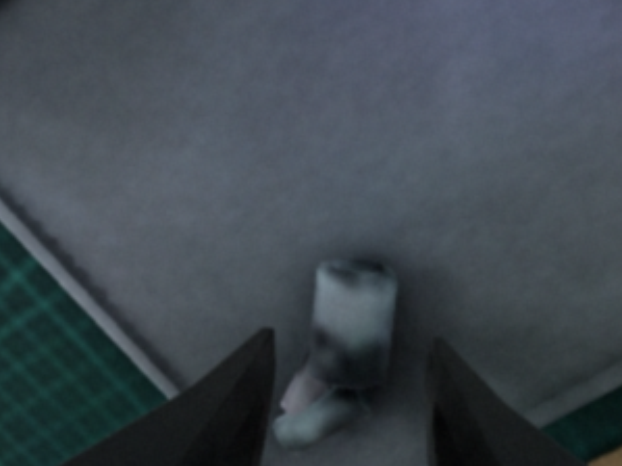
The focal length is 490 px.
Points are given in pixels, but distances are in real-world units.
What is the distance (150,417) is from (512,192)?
9.1 cm

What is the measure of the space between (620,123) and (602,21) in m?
0.023

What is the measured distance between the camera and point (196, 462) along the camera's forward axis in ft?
0.221

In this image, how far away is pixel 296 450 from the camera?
0.128 meters

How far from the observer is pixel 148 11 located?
0.377ft

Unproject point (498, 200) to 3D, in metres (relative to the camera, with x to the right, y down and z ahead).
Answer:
(0.047, -0.008, 0.116)

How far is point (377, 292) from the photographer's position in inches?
4.31

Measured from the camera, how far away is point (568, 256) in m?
0.117

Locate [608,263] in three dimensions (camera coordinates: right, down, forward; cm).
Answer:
(7.6, 0.8, 11.6)

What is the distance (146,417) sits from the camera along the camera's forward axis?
0.239 feet

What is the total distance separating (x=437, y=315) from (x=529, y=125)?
0.052 meters

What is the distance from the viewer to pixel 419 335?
0.422 feet

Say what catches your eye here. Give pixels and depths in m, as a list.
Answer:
- small twisted scrap (348, 352): 0.112 m

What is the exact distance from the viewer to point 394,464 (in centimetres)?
14.1

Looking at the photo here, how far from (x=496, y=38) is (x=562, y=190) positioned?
3.9 cm
